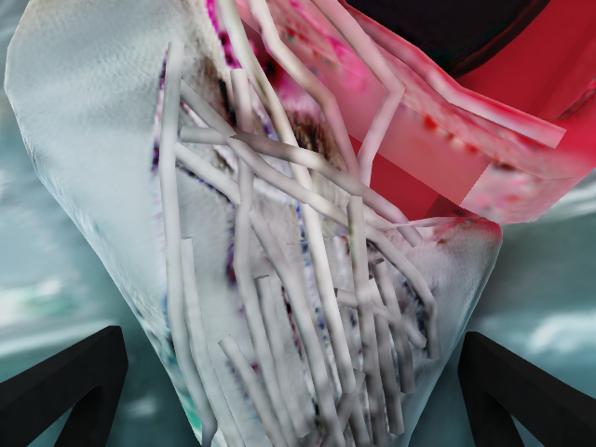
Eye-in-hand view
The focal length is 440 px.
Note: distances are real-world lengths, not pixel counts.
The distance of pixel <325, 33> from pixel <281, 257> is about 1.8 inches.
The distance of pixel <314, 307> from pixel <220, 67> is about 2.2 inches.
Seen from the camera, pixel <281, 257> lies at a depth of 3.7 inches.
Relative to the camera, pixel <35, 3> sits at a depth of 3.8 inches.
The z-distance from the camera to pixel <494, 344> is 4.0 inches.
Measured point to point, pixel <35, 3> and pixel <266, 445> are 4.3 inches apart.
